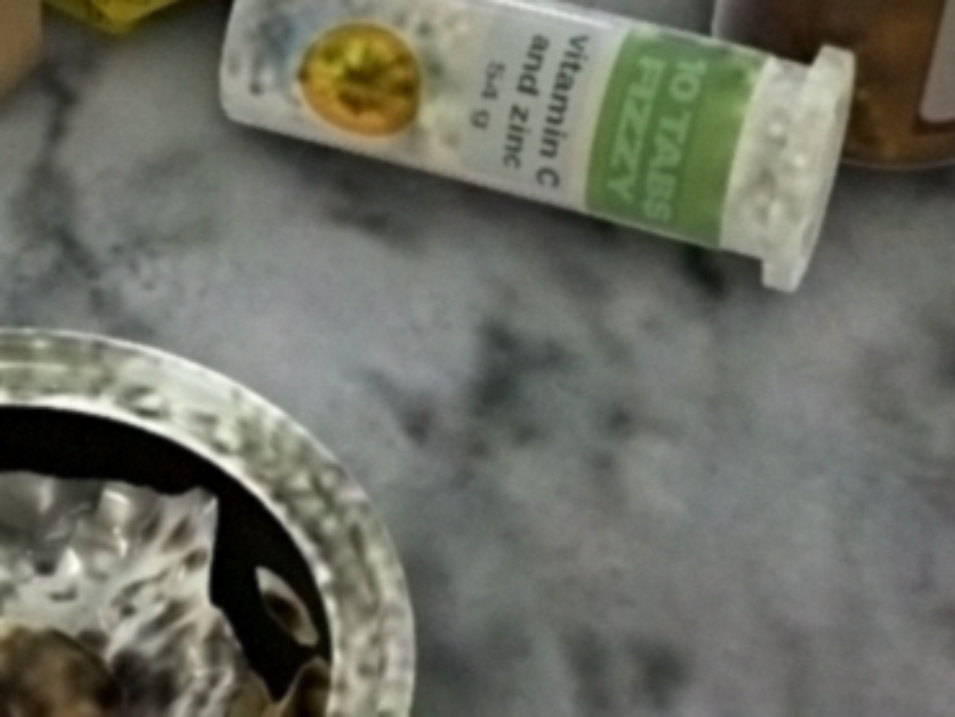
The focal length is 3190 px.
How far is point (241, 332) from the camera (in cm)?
45.0
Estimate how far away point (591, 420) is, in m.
0.439
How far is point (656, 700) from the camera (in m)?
0.404
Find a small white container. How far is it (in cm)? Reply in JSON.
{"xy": [397, 63], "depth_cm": 45.4}
